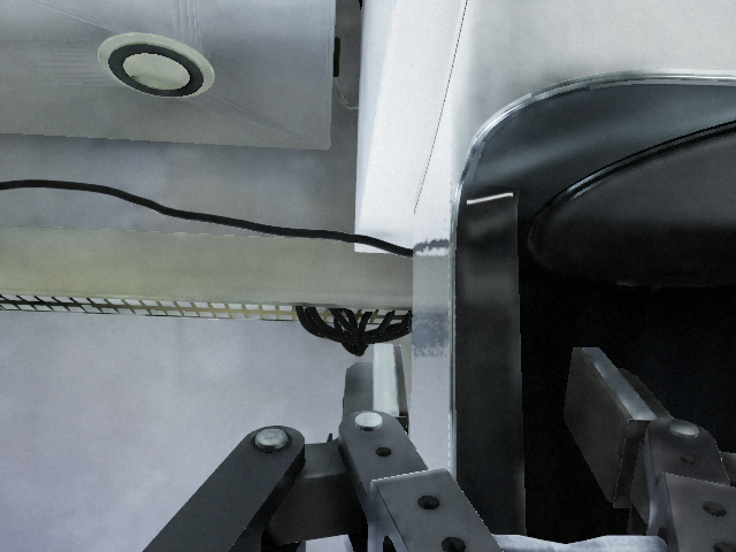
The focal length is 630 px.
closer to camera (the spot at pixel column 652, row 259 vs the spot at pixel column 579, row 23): spot at pixel column 579, row 23
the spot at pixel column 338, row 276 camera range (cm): 47.6
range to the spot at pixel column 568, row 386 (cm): 16.3
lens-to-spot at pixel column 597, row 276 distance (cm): 24.6
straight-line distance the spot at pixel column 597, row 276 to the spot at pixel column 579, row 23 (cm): 14.7
